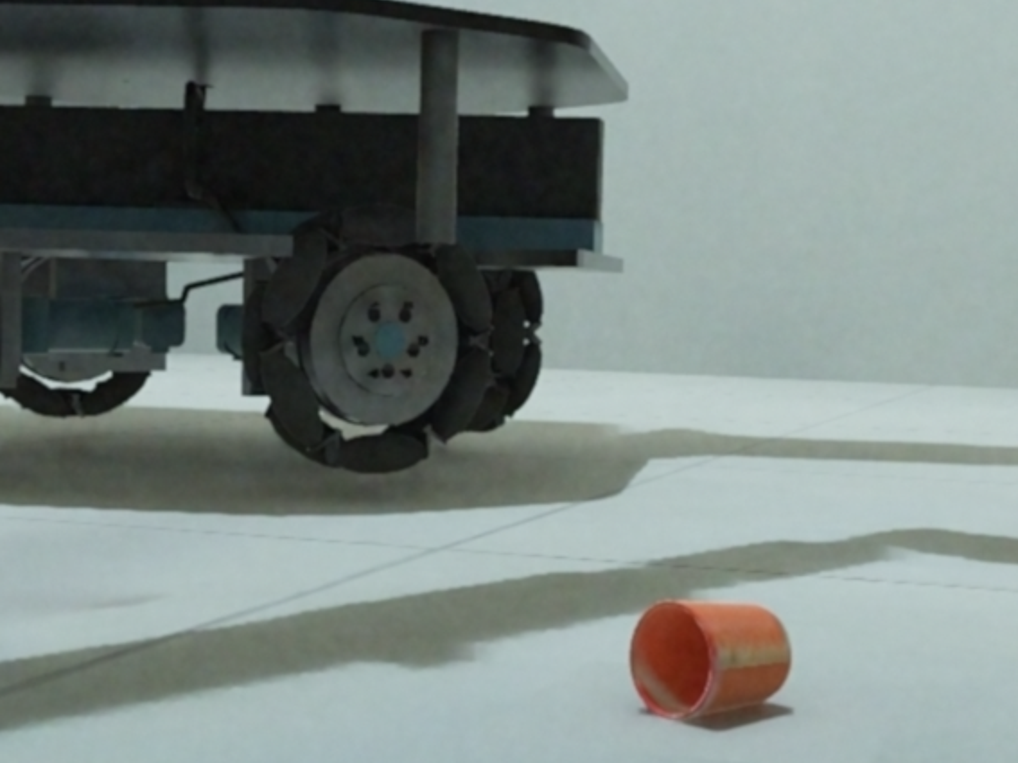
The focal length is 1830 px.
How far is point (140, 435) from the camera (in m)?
1.36
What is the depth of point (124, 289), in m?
1.28
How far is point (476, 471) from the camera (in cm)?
116.8
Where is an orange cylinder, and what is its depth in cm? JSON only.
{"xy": [701, 679], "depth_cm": 52.8}
